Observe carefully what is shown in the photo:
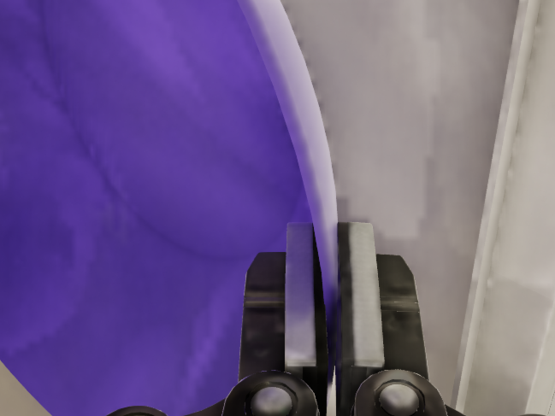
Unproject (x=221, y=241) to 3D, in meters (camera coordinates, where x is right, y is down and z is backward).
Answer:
(-0.017, 0.010, -0.217)

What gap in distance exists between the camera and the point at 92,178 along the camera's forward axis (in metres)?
0.25

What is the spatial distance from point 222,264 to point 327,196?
0.11 m

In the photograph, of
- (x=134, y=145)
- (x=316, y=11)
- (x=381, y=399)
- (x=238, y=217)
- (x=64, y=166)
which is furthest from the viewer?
(x=64, y=166)

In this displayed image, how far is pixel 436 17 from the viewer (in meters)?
0.16

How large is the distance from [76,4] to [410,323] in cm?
14.9

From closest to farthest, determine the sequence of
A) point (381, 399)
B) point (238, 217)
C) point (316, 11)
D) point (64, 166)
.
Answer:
point (381, 399) → point (316, 11) → point (238, 217) → point (64, 166)

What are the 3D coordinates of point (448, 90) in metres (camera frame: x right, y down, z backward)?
(0.039, -0.027, -0.162)

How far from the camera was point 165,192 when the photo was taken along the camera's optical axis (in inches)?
8.89

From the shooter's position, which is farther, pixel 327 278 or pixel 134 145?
pixel 134 145

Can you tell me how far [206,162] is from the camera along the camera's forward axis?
0.20 meters

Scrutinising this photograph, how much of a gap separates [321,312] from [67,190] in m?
0.16

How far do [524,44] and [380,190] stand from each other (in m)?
0.09

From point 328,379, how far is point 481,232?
1.43 inches

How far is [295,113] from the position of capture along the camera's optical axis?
0.10 meters

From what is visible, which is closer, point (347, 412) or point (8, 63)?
point (347, 412)

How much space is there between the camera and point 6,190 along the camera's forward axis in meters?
0.25

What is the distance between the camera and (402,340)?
0.11 meters

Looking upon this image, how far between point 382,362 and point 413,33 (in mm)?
85

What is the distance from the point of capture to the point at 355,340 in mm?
108

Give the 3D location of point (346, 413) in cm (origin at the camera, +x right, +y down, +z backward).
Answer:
(1.1, 3.2, -11.1)

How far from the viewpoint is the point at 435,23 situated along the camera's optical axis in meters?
0.16

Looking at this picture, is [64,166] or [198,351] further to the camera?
[64,166]
